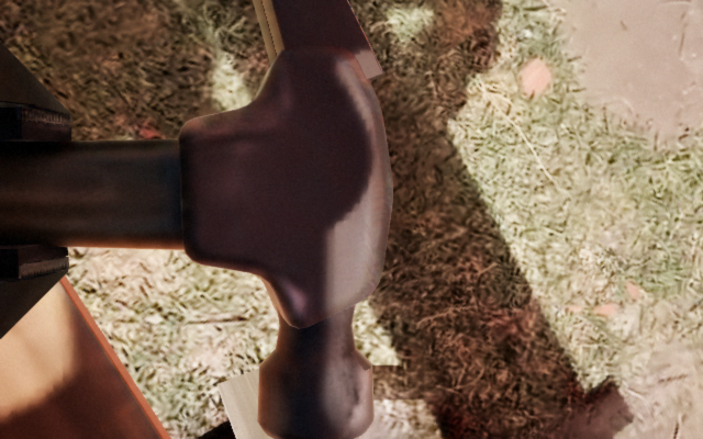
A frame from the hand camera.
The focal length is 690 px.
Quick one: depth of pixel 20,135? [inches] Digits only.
5.4
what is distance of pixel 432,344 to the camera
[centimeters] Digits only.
103.1
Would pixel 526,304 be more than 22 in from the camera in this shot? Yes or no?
Yes
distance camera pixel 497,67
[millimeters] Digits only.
1067
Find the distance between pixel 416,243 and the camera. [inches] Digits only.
40.4
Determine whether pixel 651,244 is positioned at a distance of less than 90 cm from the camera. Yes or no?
No
